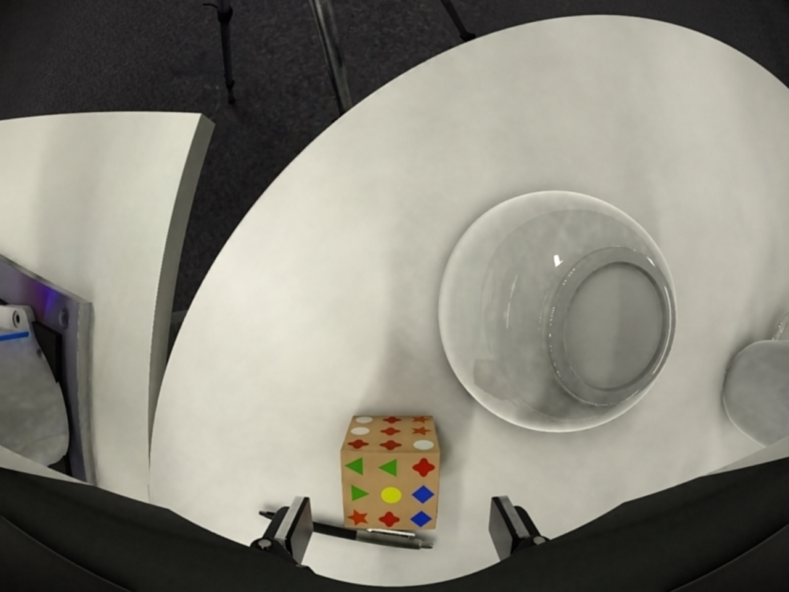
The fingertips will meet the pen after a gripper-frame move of 4.8 centimeters to the left, 7.0 centimeters down and 6.7 centimeters forward.
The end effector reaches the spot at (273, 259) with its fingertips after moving 8.2 centimeters to the left, 13.0 centimeters up and 6.3 centimeters forward.
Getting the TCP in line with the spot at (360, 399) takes 2.5 centimeters to the left and 3.9 centimeters up.
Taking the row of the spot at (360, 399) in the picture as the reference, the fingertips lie below it.
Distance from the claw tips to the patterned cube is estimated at 1.5 centimeters.
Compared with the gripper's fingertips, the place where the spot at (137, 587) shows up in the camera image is lower.
